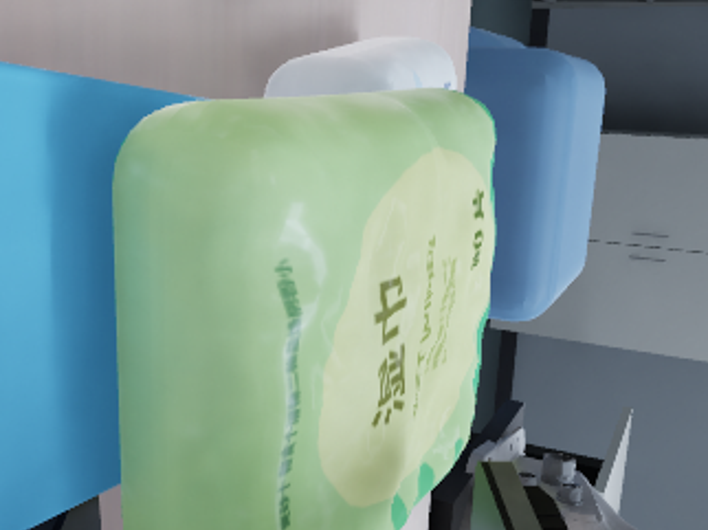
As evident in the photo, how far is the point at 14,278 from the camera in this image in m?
0.123

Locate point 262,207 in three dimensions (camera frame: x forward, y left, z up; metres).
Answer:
(0.126, 0.014, 0.008)

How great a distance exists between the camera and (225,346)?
12.9 centimetres

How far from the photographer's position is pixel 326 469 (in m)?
0.153

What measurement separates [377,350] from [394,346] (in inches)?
0.44

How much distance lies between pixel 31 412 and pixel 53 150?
0.041m

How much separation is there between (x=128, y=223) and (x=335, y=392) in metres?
0.047

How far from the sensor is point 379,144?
162mm

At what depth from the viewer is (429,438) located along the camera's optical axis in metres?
0.214

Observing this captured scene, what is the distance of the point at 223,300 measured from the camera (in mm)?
128

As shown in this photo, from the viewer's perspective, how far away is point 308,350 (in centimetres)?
13.8

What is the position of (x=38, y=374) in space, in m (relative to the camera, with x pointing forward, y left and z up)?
(0.130, 0.050, -0.017)

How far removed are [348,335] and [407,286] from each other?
0.103 ft

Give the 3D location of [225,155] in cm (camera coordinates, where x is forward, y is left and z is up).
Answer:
(12.5, 1.9, 1.6)

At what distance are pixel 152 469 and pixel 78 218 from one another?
0.043 metres

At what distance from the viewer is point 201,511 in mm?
136

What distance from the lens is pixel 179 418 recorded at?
134 mm
